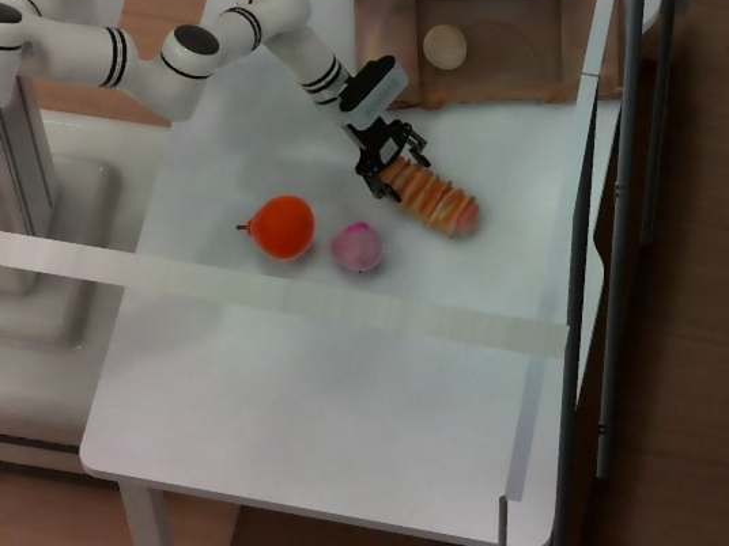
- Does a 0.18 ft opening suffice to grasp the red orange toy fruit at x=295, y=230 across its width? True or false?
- False.
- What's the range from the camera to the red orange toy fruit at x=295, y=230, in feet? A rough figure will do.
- That's 14 ft.
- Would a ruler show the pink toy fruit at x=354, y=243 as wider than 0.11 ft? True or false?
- True.
